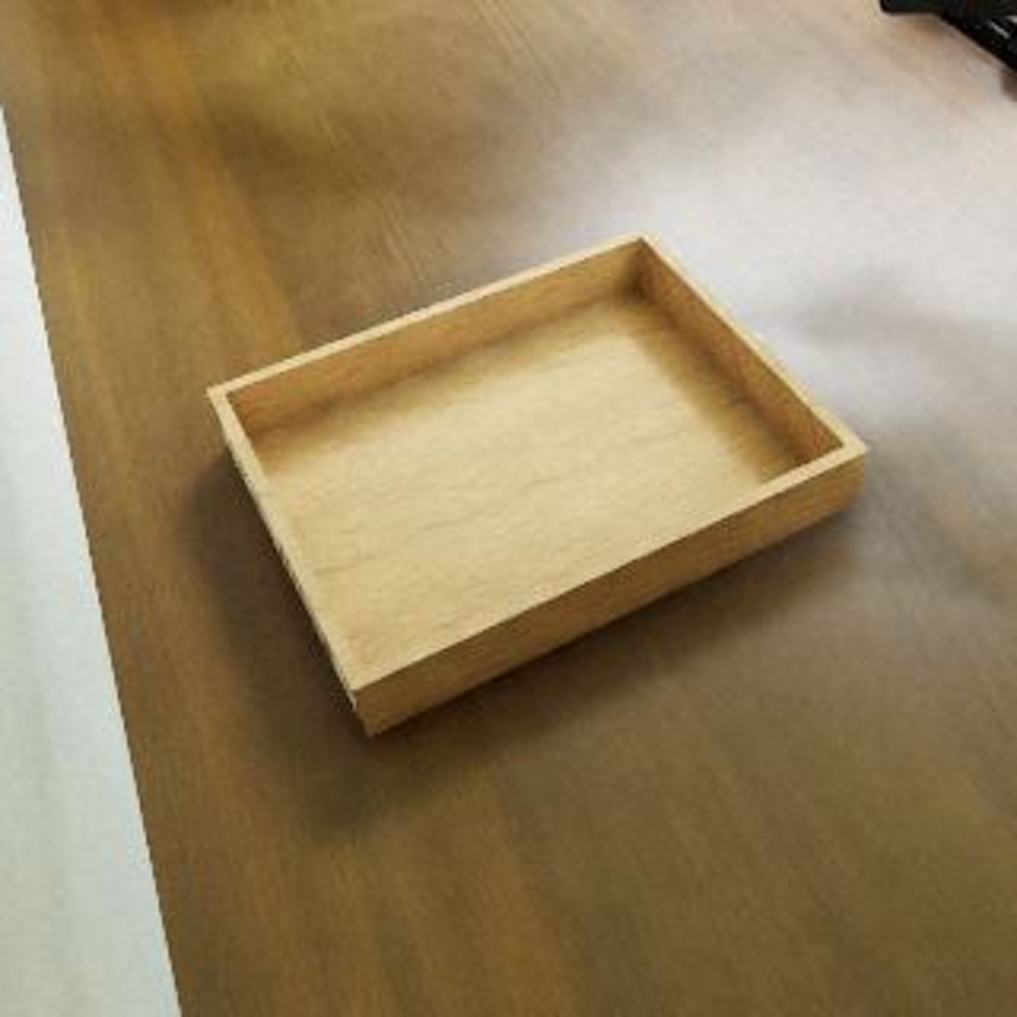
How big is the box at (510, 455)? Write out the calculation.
True size ≈ 28.8 cm
Edge pixels: (286, 564), (762, 335)
Size in the image = √((762 − 286)² + (564 − 335)²) = 528 px
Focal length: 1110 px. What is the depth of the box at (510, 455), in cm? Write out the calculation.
Distance = focal length × true size / size in the image = 1110 × 28.8 / 528 = 60.5 cm
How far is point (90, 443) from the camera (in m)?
0.653
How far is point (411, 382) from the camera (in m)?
0.669
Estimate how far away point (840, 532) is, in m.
0.590
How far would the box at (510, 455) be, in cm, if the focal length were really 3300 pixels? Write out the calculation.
Distance = focal length × true size / size in the image = 3300 × 28.8 / 528 = 180.0 cm
